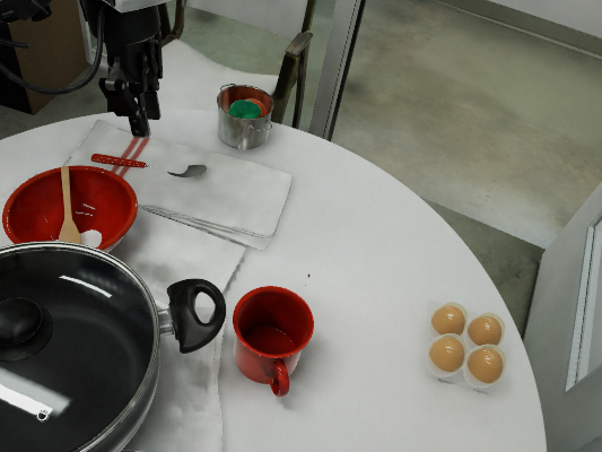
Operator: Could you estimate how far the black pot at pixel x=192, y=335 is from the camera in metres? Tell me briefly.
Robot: Looks like 0.522 m.
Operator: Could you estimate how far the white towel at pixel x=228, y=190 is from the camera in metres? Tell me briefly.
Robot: Roughly 0.803 m from the viewpoint.
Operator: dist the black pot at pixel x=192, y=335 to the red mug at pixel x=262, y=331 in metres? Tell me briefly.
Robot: Estimated: 0.148 m.
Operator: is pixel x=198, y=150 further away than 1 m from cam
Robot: No
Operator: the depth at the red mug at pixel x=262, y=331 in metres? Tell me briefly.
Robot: About 0.656 m from the camera.
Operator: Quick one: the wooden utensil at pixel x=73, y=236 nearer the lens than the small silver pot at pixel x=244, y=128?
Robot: Yes
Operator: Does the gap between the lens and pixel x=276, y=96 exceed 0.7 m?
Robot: Yes
